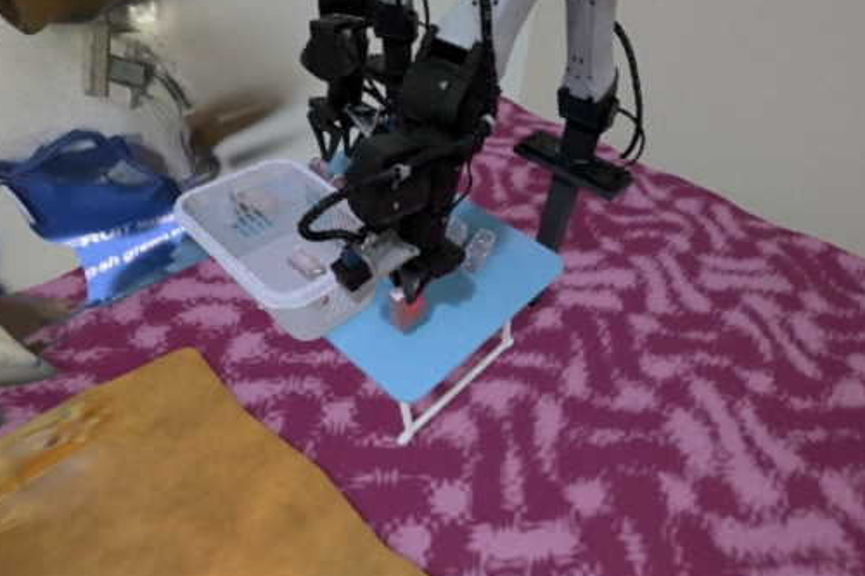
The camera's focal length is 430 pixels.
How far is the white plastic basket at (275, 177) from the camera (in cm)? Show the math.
Physical size ≈ 28.7 cm
Edge pixels: (226, 174), (359, 311)
Size in pixels = sqrt((359 - 226)^2 + (311 - 174)^2) = 191 px
Depth = focal length * physical size / size in pixels = 430 * 28.7 / 191 = 64.6 cm
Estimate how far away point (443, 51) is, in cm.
39.8
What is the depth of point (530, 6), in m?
0.398
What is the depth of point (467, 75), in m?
0.371
